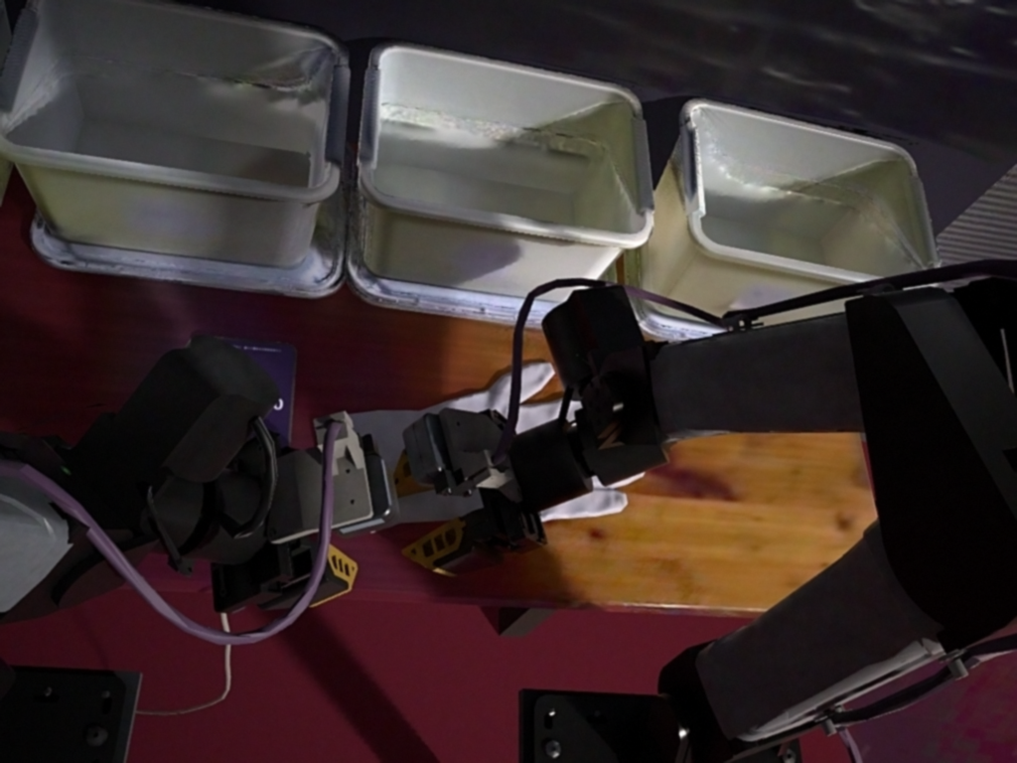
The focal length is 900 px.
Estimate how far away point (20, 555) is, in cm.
37.2
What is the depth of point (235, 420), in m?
0.474
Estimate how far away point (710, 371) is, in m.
0.474
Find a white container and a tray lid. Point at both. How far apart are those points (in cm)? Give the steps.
White container: pixel (449, 176), depth: about 84.0 cm
Tray lid: pixel (330, 243), depth: about 77.4 cm
Difference in the image plane: about 12.2 cm
Depth difference = 84.0 - 77.4 = 6.6 cm
Straight-line distance = sqrt(difference in the image plane^2 + depth difference^2) = sqrt(12.2^2 + 6.6^2) = 13.9 cm
